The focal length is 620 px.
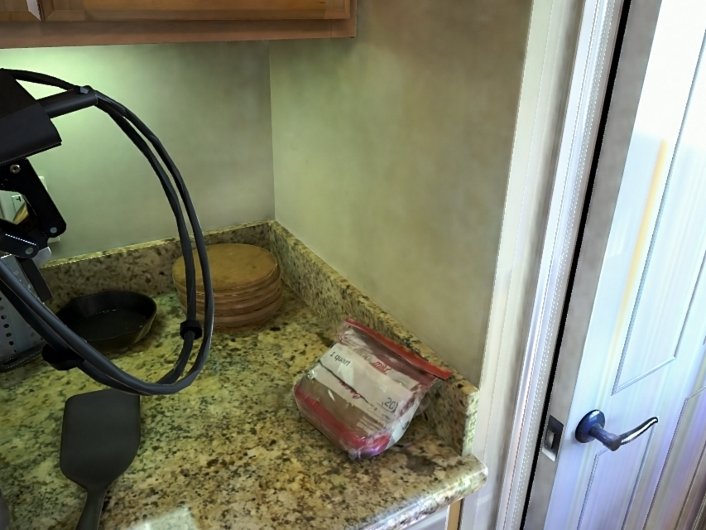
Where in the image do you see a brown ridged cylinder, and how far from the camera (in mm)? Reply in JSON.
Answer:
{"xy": [218, 316], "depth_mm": 1030}

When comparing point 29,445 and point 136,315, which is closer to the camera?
point 29,445

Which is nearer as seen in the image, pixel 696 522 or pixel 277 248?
pixel 277 248

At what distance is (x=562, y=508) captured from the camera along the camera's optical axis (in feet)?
3.037

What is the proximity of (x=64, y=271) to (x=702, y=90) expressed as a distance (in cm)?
97.0

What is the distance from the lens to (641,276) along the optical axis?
2.563 feet

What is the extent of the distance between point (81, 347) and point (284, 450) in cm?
62.2

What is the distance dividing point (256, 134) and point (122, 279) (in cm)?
35.1

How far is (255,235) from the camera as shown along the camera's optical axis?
1207 millimetres

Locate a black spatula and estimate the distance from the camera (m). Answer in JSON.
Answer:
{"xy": [112, 413], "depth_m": 0.836}

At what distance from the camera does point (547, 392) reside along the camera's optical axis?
1.055 m

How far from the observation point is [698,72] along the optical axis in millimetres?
669

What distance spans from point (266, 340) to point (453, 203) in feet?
1.456

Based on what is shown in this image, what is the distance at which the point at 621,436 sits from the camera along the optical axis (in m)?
0.840

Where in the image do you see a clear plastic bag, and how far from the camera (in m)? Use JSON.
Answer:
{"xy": [353, 371], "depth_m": 0.832}

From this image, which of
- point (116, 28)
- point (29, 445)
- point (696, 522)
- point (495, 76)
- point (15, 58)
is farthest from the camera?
point (696, 522)

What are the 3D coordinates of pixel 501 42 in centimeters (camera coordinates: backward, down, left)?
(-60.8, -22.1, -14.8)

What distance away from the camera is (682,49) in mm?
639

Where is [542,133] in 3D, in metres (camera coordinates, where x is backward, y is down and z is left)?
(-0.632, -0.136, -0.196)

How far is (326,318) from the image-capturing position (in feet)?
3.510
